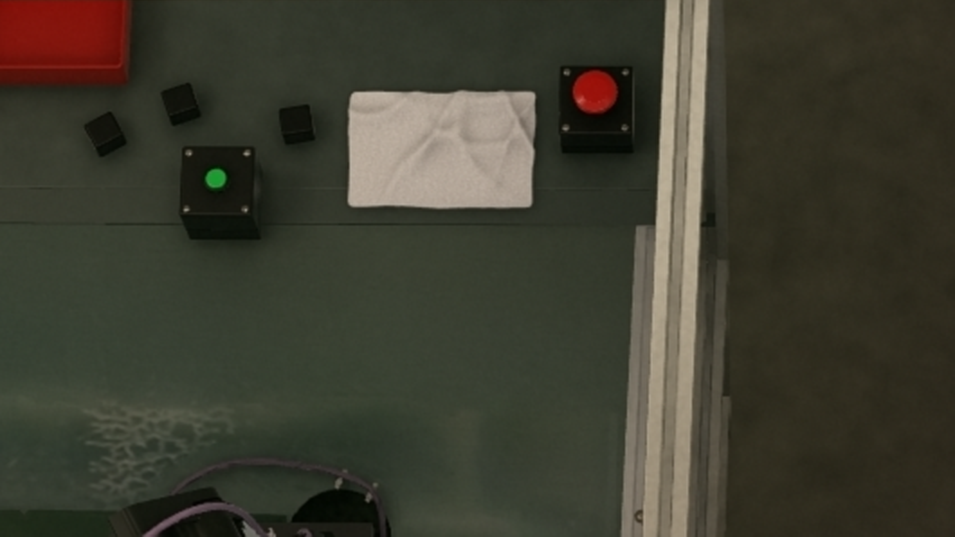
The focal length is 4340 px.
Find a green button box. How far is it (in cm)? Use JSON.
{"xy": [218, 202], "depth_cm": 396.8}
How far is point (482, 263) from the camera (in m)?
4.01
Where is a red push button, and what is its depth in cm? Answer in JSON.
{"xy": [599, 121], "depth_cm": 398.1}
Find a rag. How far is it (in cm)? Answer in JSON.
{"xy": [391, 166], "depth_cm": 404.0}
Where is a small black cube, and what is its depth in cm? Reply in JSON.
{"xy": [181, 103], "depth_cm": 405.0}
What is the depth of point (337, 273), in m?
4.02
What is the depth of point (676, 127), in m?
2.96
